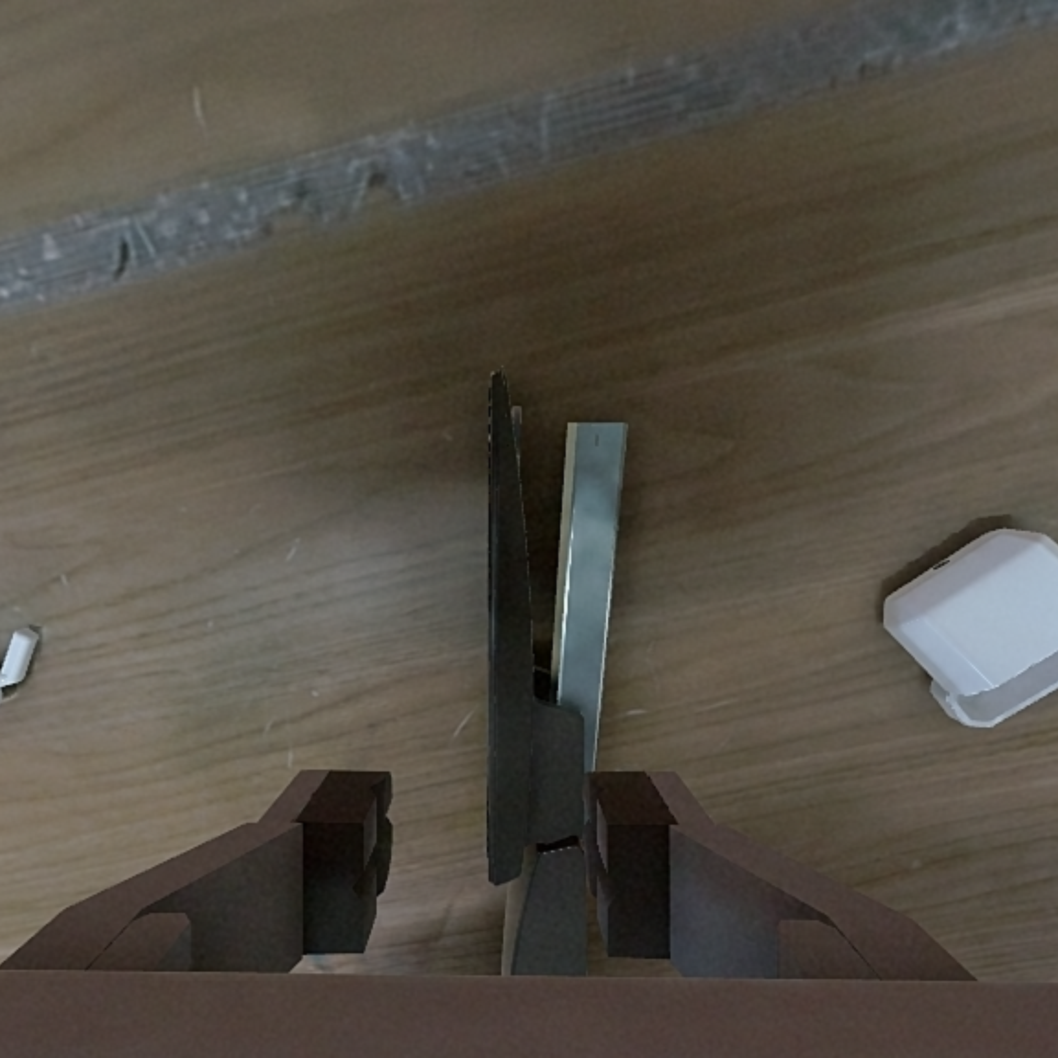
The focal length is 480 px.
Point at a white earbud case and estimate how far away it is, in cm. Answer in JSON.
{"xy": [1044, 601], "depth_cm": 14.1}
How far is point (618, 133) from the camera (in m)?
0.14
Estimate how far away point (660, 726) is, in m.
0.18
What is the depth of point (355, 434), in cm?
15.8
